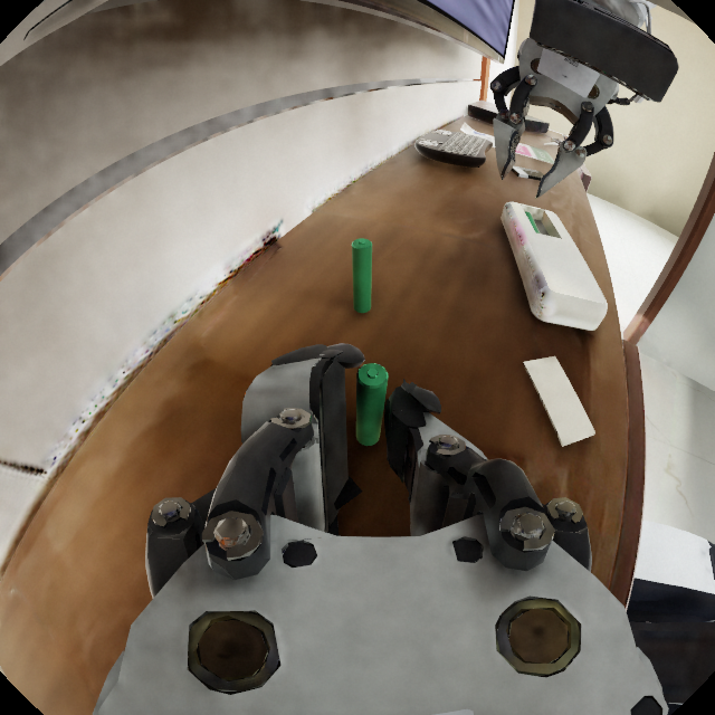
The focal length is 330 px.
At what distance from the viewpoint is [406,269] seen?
21.2 cm

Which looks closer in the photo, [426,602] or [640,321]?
[426,602]

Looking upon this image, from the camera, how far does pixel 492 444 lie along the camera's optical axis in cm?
13.5

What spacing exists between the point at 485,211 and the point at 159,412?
305mm

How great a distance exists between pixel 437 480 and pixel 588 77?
0.261 meters

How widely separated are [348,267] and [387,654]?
0.209m

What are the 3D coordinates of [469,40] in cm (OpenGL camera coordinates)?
(12.2, 34.5, -22.2)

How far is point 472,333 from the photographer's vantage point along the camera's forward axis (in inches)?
6.93

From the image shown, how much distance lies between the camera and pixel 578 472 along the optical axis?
123mm

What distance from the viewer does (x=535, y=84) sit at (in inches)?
5.61

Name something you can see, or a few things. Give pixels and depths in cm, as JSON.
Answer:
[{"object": "black mini keyboard remote", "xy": [455, 152], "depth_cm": 33.4}, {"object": "white air conditioner remote", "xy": [581, 302], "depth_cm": 16.5}]

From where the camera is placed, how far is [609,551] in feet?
0.318

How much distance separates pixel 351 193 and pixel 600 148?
22.6cm

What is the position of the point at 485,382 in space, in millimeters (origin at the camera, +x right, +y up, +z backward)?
(64, -13, -156)

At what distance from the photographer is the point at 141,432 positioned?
13.8cm

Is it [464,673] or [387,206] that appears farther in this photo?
[387,206]

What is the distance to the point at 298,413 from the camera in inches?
2.74

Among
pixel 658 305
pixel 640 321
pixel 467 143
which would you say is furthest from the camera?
pixel 640 321
